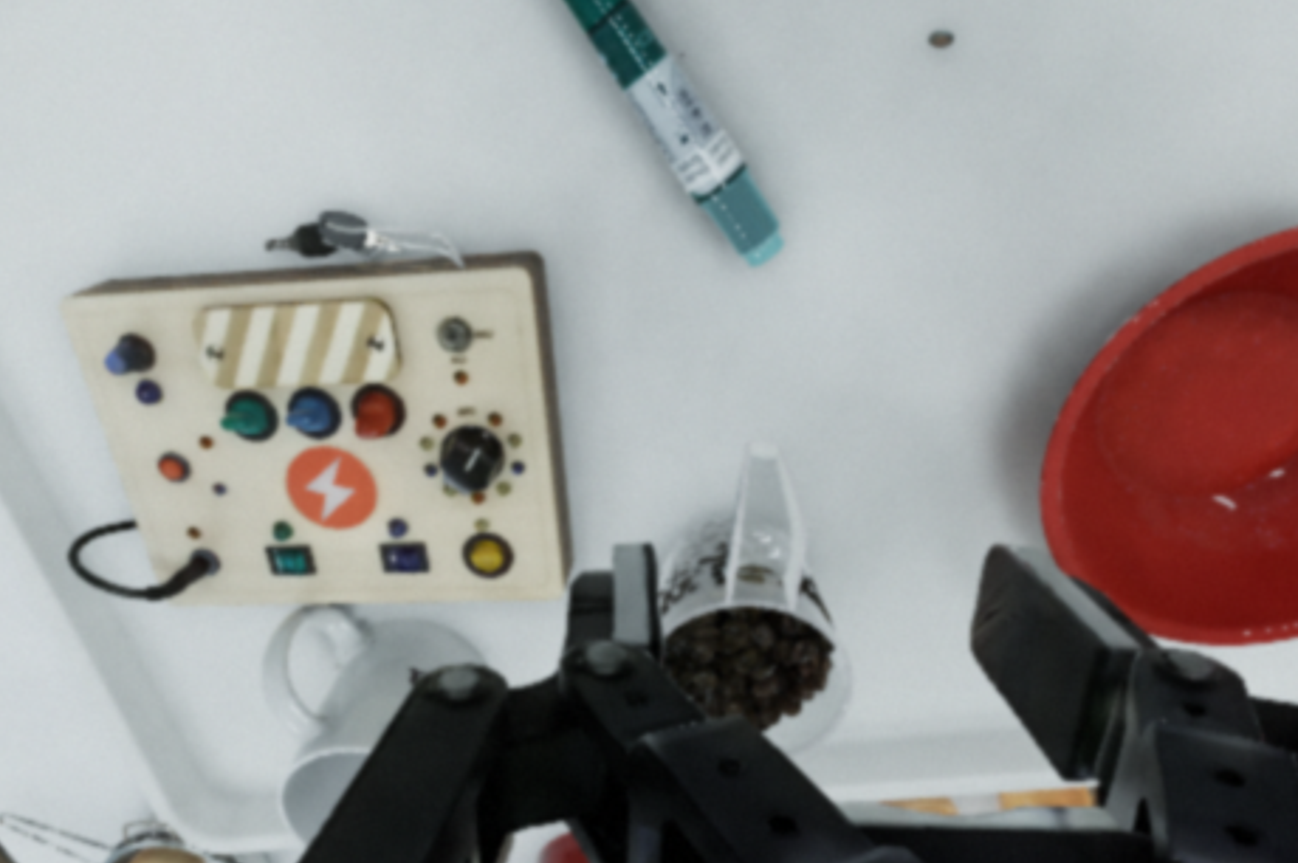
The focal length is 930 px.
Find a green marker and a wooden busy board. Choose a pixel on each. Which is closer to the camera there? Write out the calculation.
Green marker: pixel (672, 105), depth ≈ 32.5 cm
Wooden busy board: pixel (444, 427), depth ≈ 38.5 cm
Depths: 32.5 < 38.5
Answer: green marker
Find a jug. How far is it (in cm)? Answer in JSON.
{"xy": [749, 534], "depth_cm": 35.7}
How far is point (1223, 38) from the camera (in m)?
0.315
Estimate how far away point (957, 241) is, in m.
0.357
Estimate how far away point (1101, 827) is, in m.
0.092
